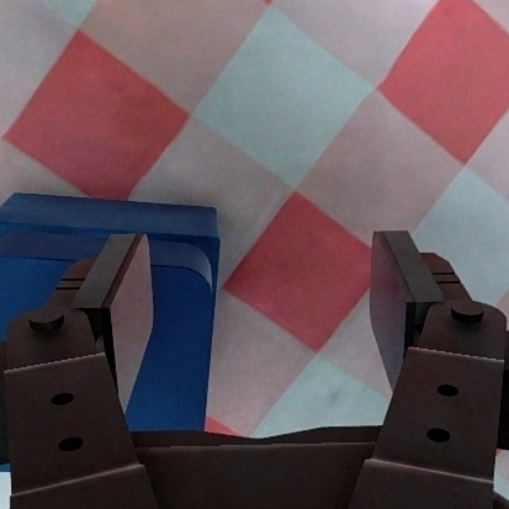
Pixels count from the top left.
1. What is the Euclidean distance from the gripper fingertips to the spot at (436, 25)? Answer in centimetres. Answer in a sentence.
The distance separating the spot at (436, 25) from the fingertips is 12 centimeters.
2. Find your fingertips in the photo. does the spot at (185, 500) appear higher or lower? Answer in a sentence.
In the photo, the spot at (185, 500) appears lower than the fingertips.
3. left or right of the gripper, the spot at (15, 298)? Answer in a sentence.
Measured against the claw, the spot at (15, 298) lies left.
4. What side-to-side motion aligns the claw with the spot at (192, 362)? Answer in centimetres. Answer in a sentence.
Measured left/right from the fingertips, the spot at (192, 362) sits 2 centimeters to the left.
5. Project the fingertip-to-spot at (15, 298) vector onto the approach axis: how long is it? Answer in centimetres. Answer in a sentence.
For the fingertips to be even with the spot at (15, 298), the arm must advance 3 centimeters.
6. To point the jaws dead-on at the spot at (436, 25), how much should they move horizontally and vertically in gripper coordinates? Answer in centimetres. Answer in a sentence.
To center the spot at (436, 25) on the tool axis, the gripper moves 6 centimeters to the right and 4 centimeters up.
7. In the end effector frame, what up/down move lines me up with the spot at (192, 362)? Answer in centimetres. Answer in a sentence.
In the end effector frame, the vertical misalignment between the approach axis and the spot at (192, 362) is 4 centimeters down.
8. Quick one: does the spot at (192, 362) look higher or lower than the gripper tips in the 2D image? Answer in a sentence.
The spot at (192, 362) is lower in the 2D image.
